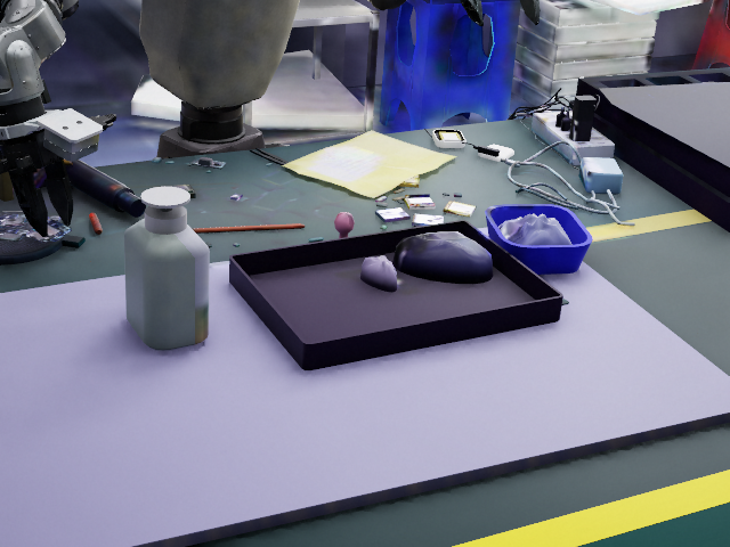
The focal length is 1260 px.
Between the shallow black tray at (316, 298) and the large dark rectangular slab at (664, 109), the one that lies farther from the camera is the large dark rectangular slab.
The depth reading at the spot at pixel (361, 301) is 4ft.
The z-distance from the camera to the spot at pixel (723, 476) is 3ft.
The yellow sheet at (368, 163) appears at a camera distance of 5ft.
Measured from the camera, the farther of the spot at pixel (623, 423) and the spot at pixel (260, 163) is the spot at pixel (260, 163).
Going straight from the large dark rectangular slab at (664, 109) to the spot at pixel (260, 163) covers 2ft.
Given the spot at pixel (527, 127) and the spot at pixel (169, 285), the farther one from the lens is the spot at pixel (527, 127).
